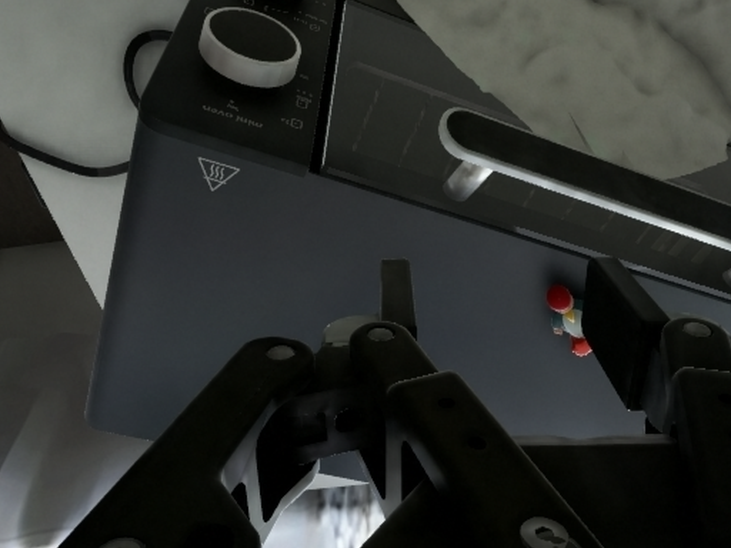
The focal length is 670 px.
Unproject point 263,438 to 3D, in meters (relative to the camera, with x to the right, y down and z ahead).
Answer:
(-0.019, 0.030, 0.125)

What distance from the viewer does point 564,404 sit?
1.202 feet

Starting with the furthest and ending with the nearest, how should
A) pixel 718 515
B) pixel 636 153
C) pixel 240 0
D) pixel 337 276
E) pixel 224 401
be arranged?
1. pixel 636 153
2. pixel 240 0
3. pixel 337 276
4. pixel 224 401
5. pixel 718 515

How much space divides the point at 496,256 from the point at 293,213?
0.092m

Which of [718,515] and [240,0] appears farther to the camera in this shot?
[240,0]

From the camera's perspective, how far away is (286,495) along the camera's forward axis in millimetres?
120

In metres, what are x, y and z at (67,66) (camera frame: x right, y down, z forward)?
(-0.200, -0.140, 0.457)

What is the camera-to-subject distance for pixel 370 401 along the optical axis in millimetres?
124

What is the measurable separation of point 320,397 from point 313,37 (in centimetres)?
26.0

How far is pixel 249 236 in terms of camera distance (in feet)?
0.958

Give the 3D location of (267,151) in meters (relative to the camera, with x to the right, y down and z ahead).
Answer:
(-0.039, -0.048, 0.267)

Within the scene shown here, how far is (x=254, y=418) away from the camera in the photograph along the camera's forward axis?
0.105m

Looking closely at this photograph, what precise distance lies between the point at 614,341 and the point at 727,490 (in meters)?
0.071

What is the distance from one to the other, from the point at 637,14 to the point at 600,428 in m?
0.250

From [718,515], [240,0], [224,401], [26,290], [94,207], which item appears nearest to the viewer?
[718,515]

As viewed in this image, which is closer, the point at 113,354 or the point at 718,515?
the point at 718,515

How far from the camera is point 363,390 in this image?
0.122 metres

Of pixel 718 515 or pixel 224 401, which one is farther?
pixel 224 401

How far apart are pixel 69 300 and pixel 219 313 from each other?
1109mm

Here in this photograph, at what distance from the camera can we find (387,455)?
4.33 inches

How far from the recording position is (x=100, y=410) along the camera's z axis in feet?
1.201

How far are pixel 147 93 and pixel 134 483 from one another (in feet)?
0.681

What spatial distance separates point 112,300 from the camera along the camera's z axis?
31.9 centimetres
